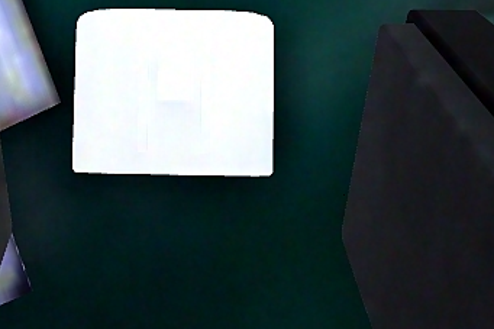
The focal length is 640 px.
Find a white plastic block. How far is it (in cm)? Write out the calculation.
Position in the image: (196, 84)
Endpoints: (75, 90), (273, 94)
Span in the image = √((273 - 75)² + (94 - 90)²) = 198 px
True span ≈ 2.8 cm
Depth = focal length · true span / span in the image = 640 · 2.8 / 198 = 9.1 cm
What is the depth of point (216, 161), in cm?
8.8
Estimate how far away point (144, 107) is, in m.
0.087
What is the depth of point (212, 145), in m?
0.088
